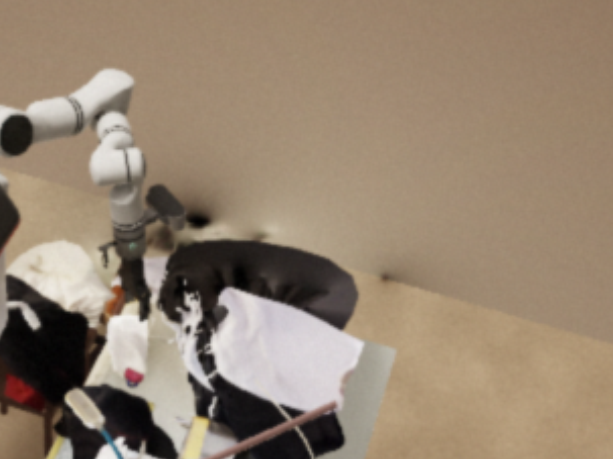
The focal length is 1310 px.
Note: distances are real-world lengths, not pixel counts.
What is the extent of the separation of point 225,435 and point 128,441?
16.9 cm

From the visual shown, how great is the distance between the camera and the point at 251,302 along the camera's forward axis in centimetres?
226.9

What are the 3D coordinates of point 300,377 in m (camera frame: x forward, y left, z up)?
(2.241, 0.010, -0.252)

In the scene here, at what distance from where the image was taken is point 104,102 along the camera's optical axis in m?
2.290

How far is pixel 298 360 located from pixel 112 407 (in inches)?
13.22

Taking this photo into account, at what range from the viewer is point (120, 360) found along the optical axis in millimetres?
2437

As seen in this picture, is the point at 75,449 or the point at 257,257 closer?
the point at 75,449

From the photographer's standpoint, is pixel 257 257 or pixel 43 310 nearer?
pixel 257 257

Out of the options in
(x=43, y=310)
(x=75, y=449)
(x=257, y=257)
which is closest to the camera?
(x=75, y=449)

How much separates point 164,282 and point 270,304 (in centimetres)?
25.4

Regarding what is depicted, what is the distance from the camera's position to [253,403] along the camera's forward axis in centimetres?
226.2

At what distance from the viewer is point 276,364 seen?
2.237 m

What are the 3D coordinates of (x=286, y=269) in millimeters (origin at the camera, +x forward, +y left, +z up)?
(2514, 39, -77)

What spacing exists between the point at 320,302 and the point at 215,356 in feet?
0.854

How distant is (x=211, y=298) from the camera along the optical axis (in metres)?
2.450

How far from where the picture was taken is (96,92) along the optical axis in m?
2.287

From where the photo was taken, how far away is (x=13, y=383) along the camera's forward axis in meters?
2.740

